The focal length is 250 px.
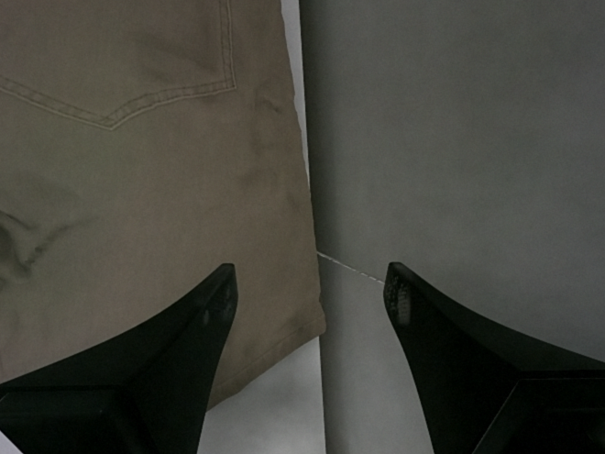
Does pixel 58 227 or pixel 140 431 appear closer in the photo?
pixel 140 431

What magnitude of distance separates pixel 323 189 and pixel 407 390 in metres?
0.192

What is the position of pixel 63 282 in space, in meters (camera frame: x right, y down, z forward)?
(-0.149, 0.035, 0.165)

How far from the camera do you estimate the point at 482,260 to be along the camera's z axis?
0.399 feet

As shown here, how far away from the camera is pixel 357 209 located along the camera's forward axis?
0.214 meters

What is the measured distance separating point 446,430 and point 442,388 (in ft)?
0.036

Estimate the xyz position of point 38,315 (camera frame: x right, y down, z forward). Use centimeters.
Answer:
(-16.5, 5.6, 16.5)

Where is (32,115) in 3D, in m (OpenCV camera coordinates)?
(-0.144, -0.059, 0.145)

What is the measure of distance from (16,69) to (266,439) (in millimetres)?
342

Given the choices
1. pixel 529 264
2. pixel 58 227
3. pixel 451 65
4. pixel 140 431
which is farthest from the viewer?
pixel 58 227

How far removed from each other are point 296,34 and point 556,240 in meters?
0.239

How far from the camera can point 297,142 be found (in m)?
0.213

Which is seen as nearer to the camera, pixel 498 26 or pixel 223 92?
pixel 498 26

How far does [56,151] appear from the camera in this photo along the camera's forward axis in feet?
0.488

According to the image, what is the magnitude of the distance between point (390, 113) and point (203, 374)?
0.175 meters

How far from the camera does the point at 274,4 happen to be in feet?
0.634

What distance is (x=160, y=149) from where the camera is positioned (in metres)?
0.163

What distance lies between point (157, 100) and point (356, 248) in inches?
6.98

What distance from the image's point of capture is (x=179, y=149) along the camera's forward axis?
0.169 meters

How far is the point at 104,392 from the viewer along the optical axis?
0.045 meters

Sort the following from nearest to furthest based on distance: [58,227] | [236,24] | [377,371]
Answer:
1. [58,227]
2. [236,24]
3. [377,371]

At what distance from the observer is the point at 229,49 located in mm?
185

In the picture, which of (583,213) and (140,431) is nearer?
(140,431)
